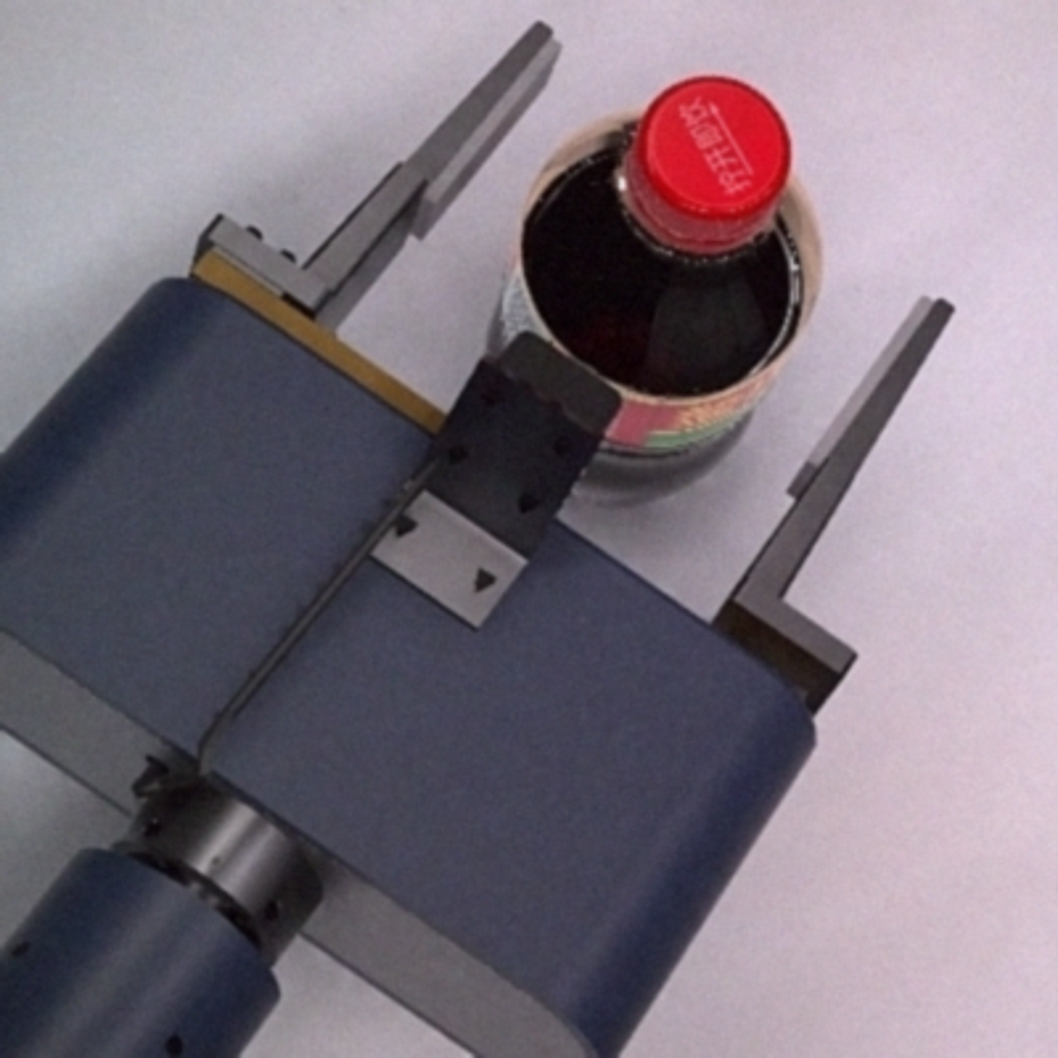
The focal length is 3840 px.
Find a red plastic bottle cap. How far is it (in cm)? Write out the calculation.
Pixel: (710, 125)
Edge pixels: (685, 234), (737, 79)
Size in the image = sqrt((737 - 685)^2 + (234 - 79)^2) = 163 px
Real size ≈ 3.1 cm
Depth = focal length * real size / size in the image = 3840 * 3.1 / 163 = 73.0 cm
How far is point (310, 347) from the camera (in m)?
0.740
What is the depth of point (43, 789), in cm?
82.8
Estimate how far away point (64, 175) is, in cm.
86.4
